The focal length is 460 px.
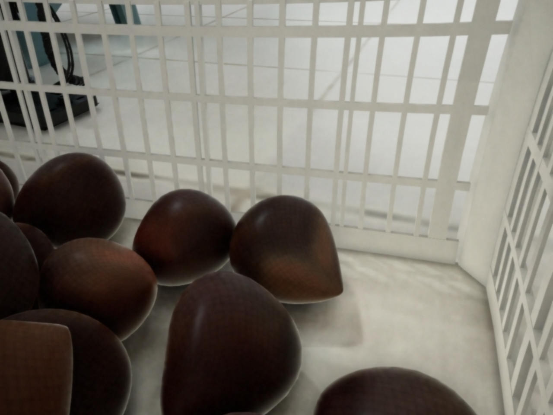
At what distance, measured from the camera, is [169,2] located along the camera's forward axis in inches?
8.36

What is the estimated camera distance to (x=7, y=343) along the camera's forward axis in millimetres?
100

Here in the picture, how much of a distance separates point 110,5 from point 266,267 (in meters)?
0.782

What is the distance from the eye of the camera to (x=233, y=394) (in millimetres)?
132

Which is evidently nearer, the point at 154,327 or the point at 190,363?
the point at 190,363

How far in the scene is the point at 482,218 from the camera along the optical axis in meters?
0.215

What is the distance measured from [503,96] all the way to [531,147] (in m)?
0.029

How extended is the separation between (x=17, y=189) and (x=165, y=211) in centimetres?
13.0

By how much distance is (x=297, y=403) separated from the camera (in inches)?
6.79

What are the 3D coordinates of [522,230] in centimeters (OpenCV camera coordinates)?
(9.3, 0.9, 17.4)

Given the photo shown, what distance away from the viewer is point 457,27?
184 millimetres

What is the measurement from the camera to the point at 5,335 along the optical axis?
102 millimetres

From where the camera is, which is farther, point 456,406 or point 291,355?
point 291,355

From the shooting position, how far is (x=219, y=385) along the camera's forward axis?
0.130m

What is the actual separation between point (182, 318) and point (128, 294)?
0.135 ft

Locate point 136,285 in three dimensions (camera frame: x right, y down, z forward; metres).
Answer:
(-0.054, 0.030, 0.175)

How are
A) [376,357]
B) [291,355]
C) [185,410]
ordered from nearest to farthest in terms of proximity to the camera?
[185,410]
[291,355]
[376,357]

